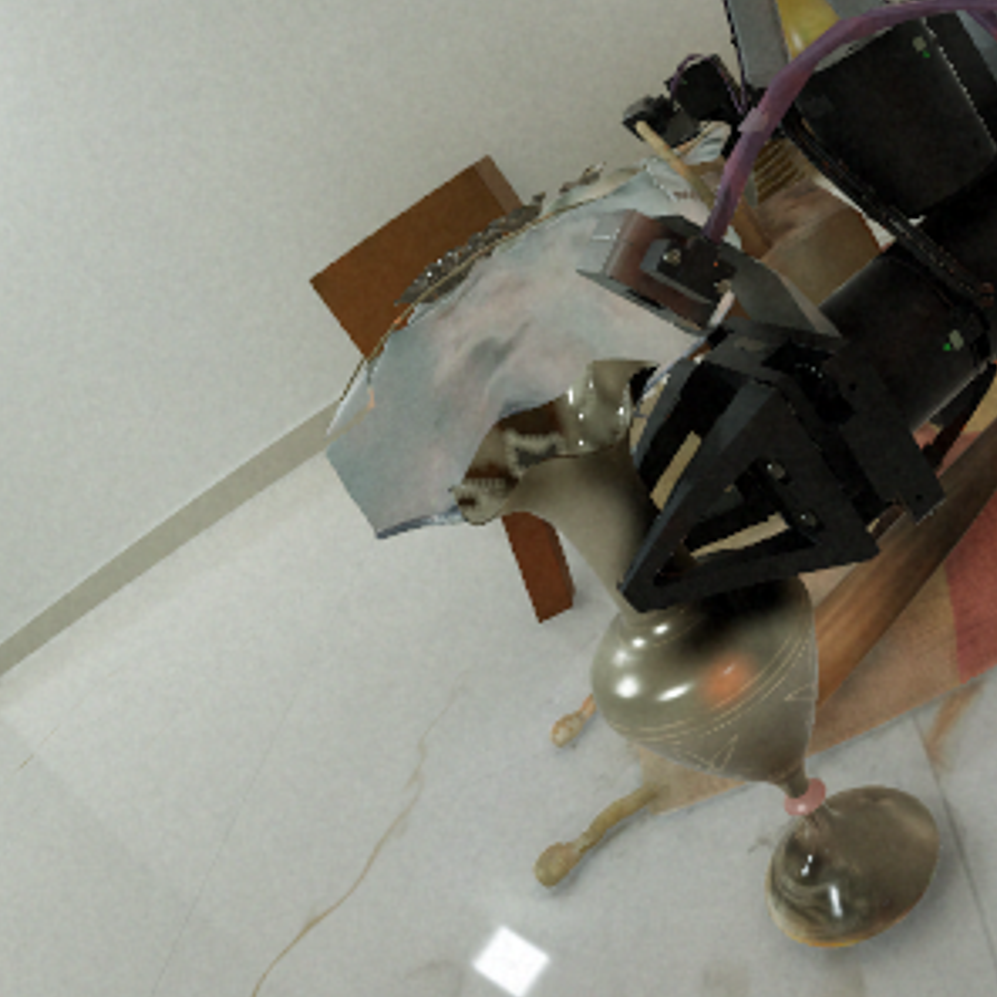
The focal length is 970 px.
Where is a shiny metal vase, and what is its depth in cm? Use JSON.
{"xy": [712, 688], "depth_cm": 30.2}
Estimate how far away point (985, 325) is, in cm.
30.4
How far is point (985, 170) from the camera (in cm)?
29.5
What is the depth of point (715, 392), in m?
0.341
